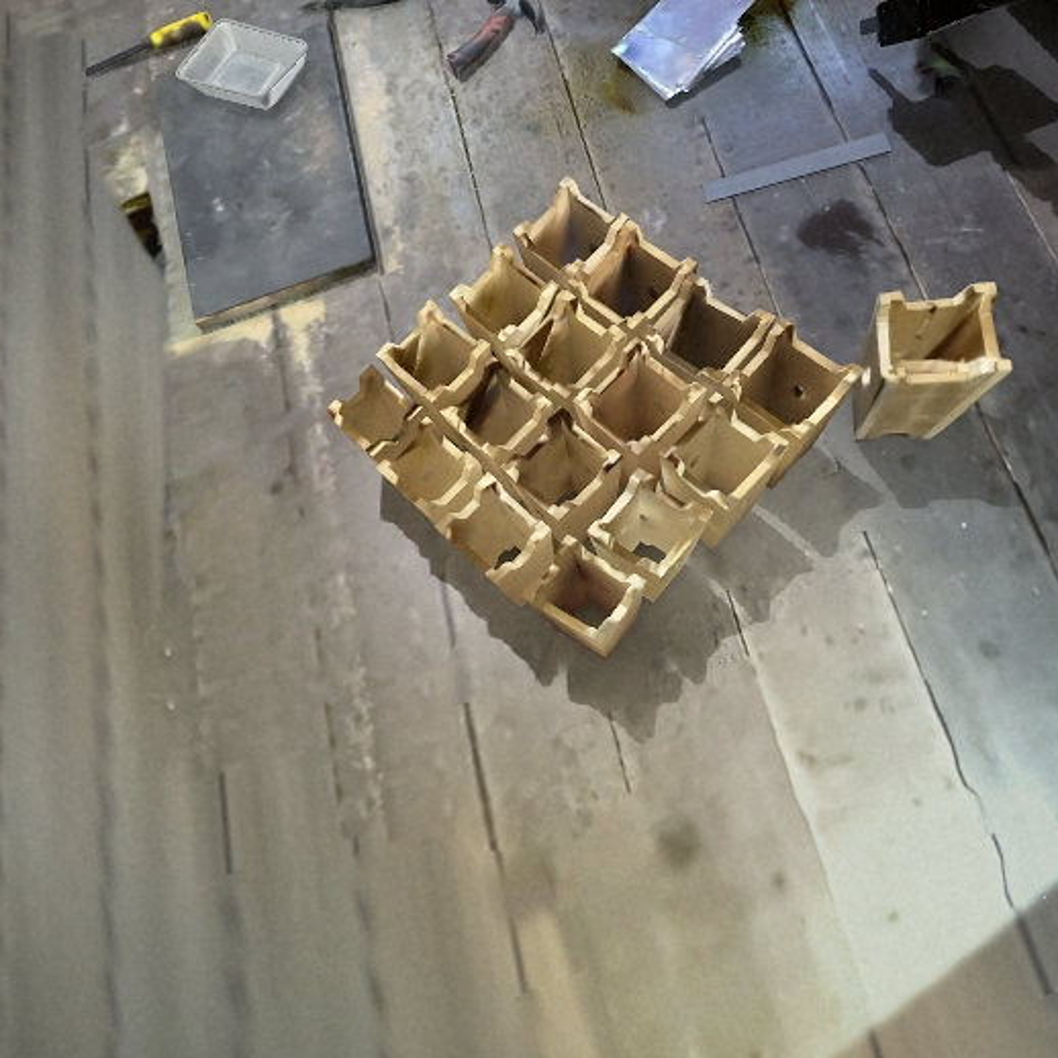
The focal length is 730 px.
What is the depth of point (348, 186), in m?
1.074
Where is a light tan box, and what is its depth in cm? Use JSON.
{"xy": [905, 362], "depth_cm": 78.4}
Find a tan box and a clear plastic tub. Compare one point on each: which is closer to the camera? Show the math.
Tan box: pixel (511, 521), depth ≈ 79.5 cm
Clear plastic tub: pixel (225, 72), depth ≈ 119.7 cm
Comparison: 79.5 < 119.7
Closer: tan box
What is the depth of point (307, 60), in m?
1.165
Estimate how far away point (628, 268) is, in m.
0.839
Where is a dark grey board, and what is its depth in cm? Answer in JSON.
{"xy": [276, 213], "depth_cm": 108.9}
